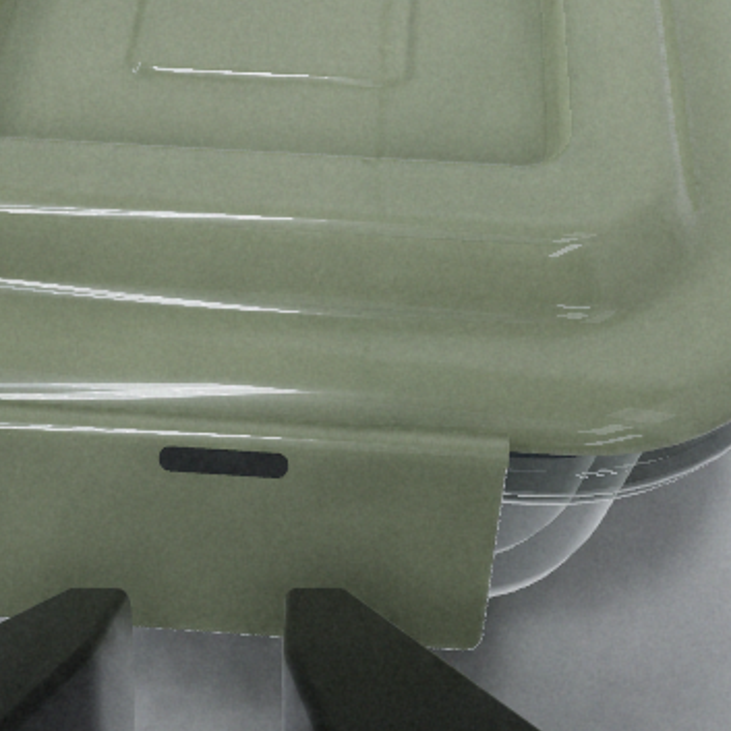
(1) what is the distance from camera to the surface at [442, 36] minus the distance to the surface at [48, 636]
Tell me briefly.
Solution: It's 5.4 cm farther away.
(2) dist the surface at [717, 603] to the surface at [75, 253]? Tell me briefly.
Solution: Roughly 9.1 cm in a straight line.
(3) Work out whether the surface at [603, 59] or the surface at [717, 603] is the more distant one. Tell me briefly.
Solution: The surface at [717, 603] is farther.
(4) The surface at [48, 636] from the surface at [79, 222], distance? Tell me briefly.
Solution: Roughly 4.4 cm in a straight line.
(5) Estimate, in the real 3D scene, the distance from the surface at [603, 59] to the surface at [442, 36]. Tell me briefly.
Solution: It comes to 1.6 cm.
